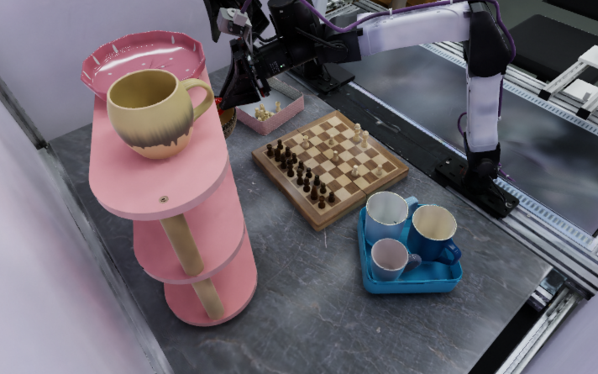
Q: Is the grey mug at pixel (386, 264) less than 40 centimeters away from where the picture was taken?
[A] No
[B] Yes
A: A
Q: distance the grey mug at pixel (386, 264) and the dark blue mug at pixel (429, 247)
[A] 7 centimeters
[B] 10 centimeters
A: B
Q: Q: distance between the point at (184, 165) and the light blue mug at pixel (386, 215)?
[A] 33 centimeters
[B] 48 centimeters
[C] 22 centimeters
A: B
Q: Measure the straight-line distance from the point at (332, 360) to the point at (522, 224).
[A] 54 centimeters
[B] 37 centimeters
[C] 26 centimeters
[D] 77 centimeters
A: A
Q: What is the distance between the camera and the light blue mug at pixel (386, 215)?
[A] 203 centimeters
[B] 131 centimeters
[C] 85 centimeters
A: C
